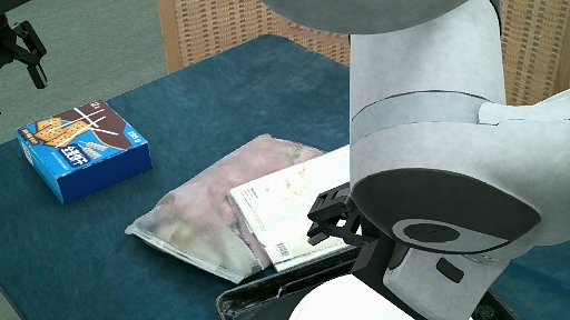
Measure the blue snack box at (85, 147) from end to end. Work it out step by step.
Real span ≈ 16.1 cm
Edge pixels: (34, 169), (133, 127)
Span in the image = √((133 - 34)² + (169 - 127)²) = 108 px
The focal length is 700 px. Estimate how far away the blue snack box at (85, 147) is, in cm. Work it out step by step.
Depth = focal length · real span / span in the image = 700 · 16.1 / 108 = 104.4 cm
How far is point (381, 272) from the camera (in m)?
0.50
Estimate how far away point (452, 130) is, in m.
0.38
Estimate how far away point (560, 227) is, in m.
0.42
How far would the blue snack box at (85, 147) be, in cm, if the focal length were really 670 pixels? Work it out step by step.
Depth = focal length · real span / span in the image = 670 · 16.1 / 108 = 99.9 cm
